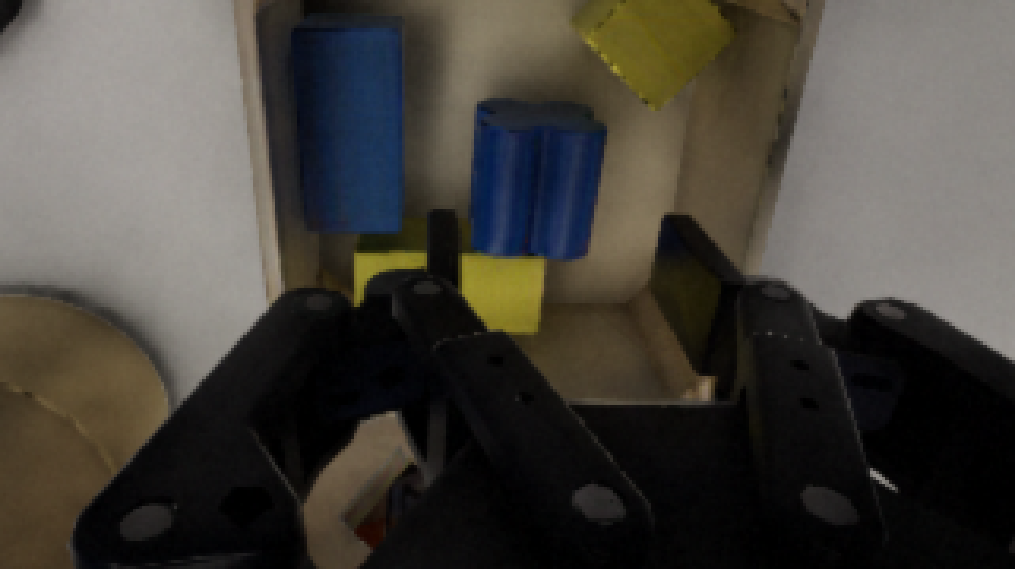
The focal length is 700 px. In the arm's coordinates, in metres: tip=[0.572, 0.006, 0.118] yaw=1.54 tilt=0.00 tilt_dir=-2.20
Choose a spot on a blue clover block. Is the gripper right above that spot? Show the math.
Blue clover block: at (532, 175)
Going straight down, the gripper lands at: (535, 191)
Offset right in the image ≈ -0.002 m
Offset up in the image ≈ 0.006 m
Image right, in the arm's axes = (cos(yaw), sin(yaw)) = (cos(1.54), sin(1.54)) = (0.031, 1.000)
Image up, in the arm's axes = (-sin(yaw), cos(yaw)) = (-1.000, 0.031)
Move = offset right × image right + offset up × image up = -0.002 × (0.031, 1.000) + 0.006 × (-1.000, 0.031) = (-0.006, -0.002) m
New position = tip + move = (0.572, 0.006) + (-0.006, -0.002) = (0.566, 0.004) m
Length of the move = √((-0.006)² + (-0.002)²) = 0.006 m
Lined up (within 0.02 m)? 0.006 < 0.02, so yes
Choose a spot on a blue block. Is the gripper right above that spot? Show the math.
Blue block: at (343, 48)
Going straight down, the gripper lands at: (535, 191)
Offset right in the image ≈ -0.055 m
Offset up in the image ≈ 0.038 m
Image right, in the arm's axes = (cos(yaw), sin(yaw)) = (cos(1.54), sin(1.54)) = (0.031, 1.000)
Image up, in the arm's axes = (-sin(yaw), cos(yaw)) = (-1.000, 0.031)
Move = offset right × image right + offset up × image up = -0.055 × (0.031, 1.000) + 0.038 × (-1.000, 0.031) = (-0.040, -0.054) m
New position = tip + move = (0.572, 0.006) + (-0.040, -0.054) = (0.532, -0.048) m
Length of the move = √((-0.040)² + (-0.054)²) = 0.067 m
Lined up (within 0.02 m)? 0.067 ≥ 0.02, so no
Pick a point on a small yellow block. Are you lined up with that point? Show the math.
Small yellow block: at (668, 14)
Going straight down, the gripper lands at: (535, 191)
Offset right in the image ≈ 0.030 m
Offset up in the image ≈ 0.050 m
Image right, in the arm's axes = (cos(yaw), sin(yaw)) = (cos(1.54), sin(1.54)) = (0.031, 1.000)
Image up, in the arm's axes = (-sin(yaw), cos(yaw)) = (-1.000, 0.031)
Move = offset right × image right + offset up × image up = 0.030 × (0.031, 1.000) + 0.050 × (-1.000, 0.031) = (-0.049, 0.032) m
New position = tip + move = (0.572, 0.006) + (-0.049, 0.032) = (0.523, 0.038) m
Length of the move = √((-0.049)² + 0.032²) = 0.059 m
Lined up (within 0.02 m)? 0.059 ≥ 0.02, so no
